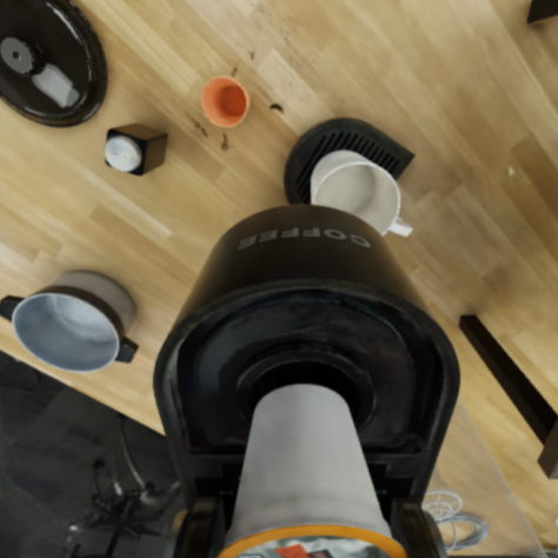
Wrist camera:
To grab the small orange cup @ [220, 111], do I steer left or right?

left

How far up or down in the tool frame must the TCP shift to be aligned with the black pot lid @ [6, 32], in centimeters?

up by 21.4 centimeters

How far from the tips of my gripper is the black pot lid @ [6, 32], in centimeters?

42.3 centimeters

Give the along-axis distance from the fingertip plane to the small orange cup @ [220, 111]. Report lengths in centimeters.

27.3 centimeters

